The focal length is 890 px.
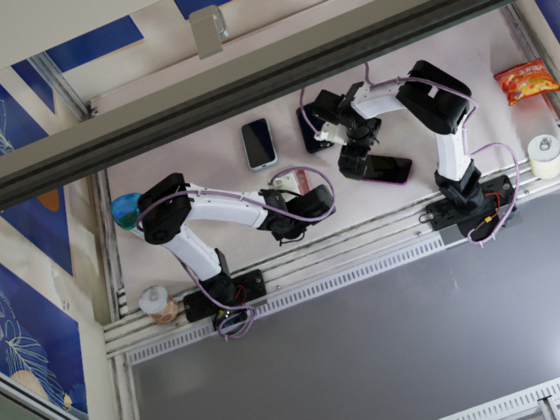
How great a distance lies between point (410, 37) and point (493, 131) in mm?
1059

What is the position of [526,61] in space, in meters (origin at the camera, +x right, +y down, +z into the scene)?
(0.606, -0.365, 2.181)

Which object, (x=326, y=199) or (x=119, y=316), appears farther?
(x=119, y=316)

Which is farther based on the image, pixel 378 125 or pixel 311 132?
pixel 311 132

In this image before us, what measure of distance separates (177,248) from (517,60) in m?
0.97

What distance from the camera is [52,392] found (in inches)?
70.92

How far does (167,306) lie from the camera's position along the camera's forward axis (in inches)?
82.03

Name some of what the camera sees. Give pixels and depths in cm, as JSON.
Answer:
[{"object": "red-orange packet", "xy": [521, 78], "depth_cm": 208.2}, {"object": "phone", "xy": [255, 133], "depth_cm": 232.1}, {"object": "cylindrical container", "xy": [157, 310], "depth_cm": 207.1}]

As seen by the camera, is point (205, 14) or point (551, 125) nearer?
point (205, 14)

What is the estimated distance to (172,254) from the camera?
222.6cm

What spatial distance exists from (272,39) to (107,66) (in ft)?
1.55

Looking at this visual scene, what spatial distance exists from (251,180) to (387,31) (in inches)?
46.97

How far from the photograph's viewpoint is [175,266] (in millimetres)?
2205

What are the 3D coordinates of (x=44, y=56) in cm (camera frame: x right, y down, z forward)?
(-63.1, -41.2, 239.3)

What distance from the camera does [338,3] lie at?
247.4 centimetres

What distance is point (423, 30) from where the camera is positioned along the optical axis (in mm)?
1106

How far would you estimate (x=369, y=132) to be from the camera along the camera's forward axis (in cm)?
200.3

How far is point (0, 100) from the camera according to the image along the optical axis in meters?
2.10
